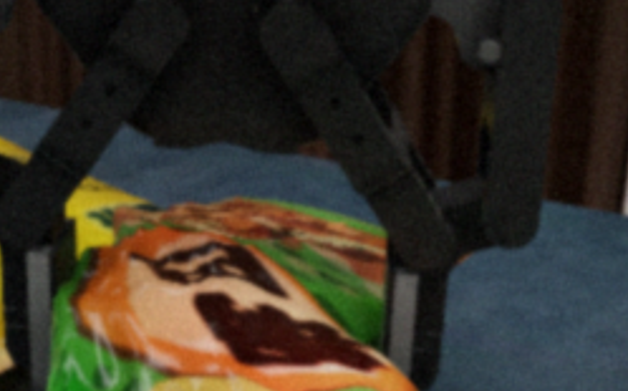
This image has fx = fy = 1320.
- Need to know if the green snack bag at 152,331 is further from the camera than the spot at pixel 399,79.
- No.
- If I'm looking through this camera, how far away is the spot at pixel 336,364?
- Depth: 27.8 centimeters.
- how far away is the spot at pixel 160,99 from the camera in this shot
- That's 28.0 centimeters.
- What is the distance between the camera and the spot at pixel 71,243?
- I'd estimate 31.1 centimeters.
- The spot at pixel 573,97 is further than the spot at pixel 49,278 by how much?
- That's about 61.9 centimeters.
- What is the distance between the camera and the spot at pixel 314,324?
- About 29.3 centimeters from the camera.
